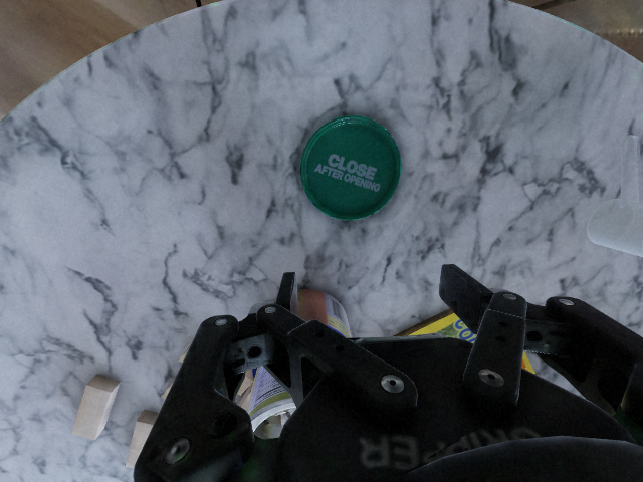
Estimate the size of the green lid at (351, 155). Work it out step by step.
Real size ≈ 8.6 cm
Endpoints: (351, 115), (351, 220)
Size in pixels = 220 - 115 = 105 px
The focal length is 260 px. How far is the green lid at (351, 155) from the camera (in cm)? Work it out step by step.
Distance from the camera = focal length · real size / size in pixels = 260 · 8.6 / 105 = 21.3 cm
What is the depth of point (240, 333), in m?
0.102
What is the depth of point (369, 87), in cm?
21.2
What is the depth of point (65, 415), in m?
0.301
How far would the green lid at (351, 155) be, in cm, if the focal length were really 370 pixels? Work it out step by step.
Distance from the camera = focal length · real size / size in pixels = 370 · 8.6 / 105 = 30.3 cm
